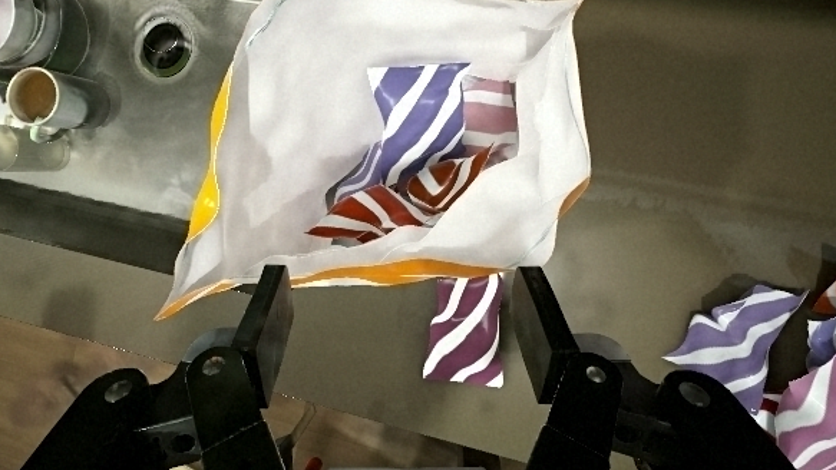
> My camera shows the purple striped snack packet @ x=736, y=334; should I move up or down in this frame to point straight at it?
down
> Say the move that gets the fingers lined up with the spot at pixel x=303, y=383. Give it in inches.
left 3.8 inches, then down 11.6 inches
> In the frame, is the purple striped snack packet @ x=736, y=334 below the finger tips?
yes
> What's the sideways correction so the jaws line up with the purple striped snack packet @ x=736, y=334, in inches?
right 10.9 inches
